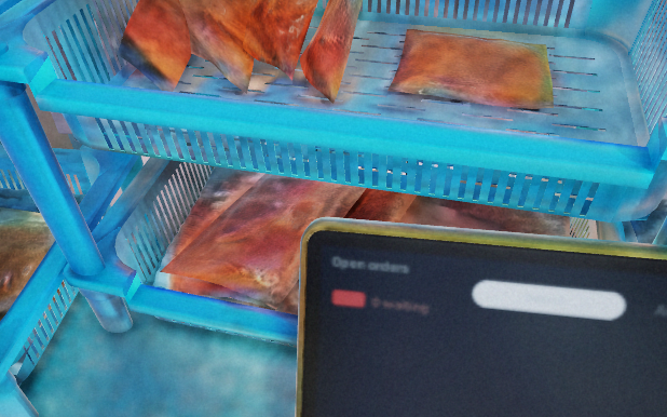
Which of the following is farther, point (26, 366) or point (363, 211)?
point (363, 211)

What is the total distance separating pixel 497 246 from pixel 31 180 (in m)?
0.210

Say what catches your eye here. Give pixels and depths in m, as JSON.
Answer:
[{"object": "blue plastic rack", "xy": [615, 182], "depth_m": 0.186}]

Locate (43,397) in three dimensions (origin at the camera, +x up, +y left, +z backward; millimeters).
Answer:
(-107, 164, -326)

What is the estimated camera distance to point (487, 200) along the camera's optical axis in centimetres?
22.8

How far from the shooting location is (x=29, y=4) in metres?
0.258

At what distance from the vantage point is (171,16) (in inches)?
11.47

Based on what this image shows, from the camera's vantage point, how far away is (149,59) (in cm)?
28.7

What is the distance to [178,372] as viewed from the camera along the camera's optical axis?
33.6 cm

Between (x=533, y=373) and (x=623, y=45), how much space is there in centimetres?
20.3

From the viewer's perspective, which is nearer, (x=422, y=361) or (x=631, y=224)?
(x=422, y=361)

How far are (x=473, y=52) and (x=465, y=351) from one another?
16.9 cm

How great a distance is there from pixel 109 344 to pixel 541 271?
0.867ft

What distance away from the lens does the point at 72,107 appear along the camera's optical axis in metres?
0.223

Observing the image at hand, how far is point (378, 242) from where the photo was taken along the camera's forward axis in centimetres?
20.6

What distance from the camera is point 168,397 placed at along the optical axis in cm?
32.4

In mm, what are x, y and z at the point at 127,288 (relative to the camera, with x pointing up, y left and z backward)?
(-44, 112, -314)
